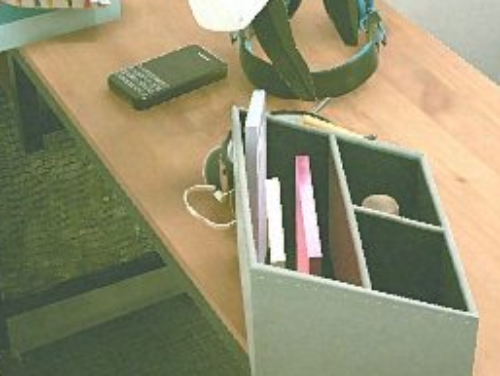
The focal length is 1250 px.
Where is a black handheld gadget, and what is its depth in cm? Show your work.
Location: (195, 65)
Endpoints: (116, 96), (218, 58)
Span in pixels = sqrt((218 - 116)**2 + (96 - 58)**2) = 109 px
True span ~ 10.1 cm
Depth = focal length * true span / span in pixels = 1250 * 10.1 / 109 = 115.8 cm
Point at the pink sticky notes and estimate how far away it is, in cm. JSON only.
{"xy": [306, 203], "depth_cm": 79.9}
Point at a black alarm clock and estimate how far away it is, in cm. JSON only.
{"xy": [218, 168], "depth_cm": 96.0}
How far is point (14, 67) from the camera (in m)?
1.245
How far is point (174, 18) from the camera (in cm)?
124.5
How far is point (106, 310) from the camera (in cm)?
194.8
